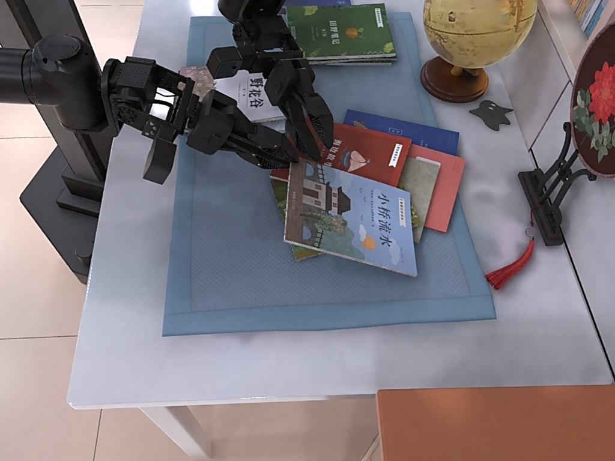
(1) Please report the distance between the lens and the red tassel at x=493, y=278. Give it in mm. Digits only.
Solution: 852
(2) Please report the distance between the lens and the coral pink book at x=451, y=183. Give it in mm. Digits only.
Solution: 938
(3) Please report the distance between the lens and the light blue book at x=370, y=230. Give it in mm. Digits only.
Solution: 827
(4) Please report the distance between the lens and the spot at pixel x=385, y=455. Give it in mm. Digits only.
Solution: 490
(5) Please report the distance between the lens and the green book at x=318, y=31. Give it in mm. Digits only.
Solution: 1134
